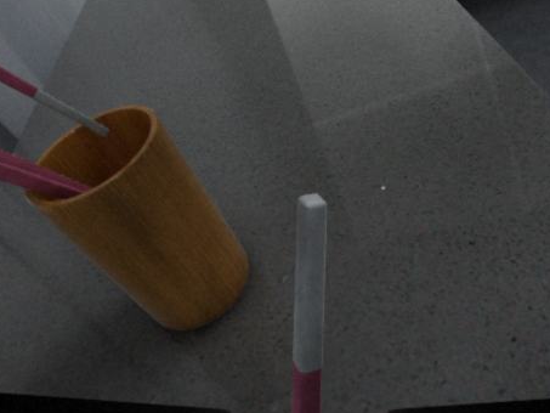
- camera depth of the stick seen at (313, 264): 9.2 centimeters.
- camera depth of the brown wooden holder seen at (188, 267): 30.4 centimeters.
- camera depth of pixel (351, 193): 37.2 centimeters.
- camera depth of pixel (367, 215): 35.1 centimeters.
